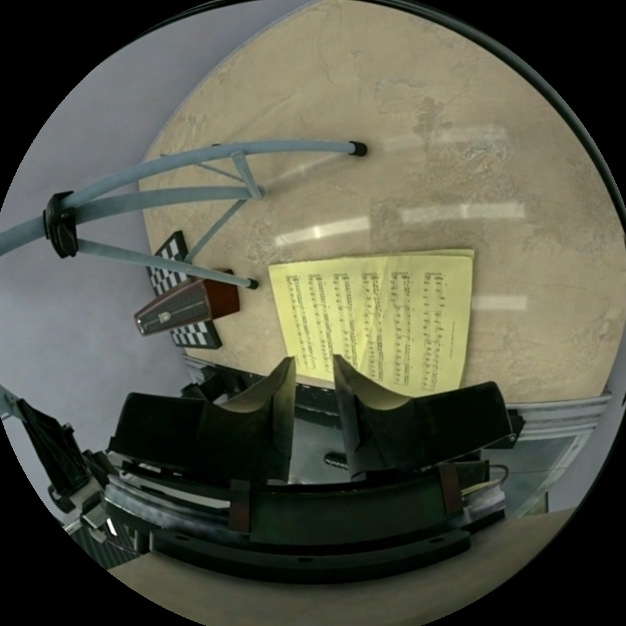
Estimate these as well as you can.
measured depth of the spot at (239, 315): 18 inches
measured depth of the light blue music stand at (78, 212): 4 inches
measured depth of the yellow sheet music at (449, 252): 9 inches
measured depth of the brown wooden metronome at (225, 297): 16 inches
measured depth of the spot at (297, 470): 26 inches
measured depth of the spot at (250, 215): 14 inches
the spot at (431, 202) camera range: 8 inches
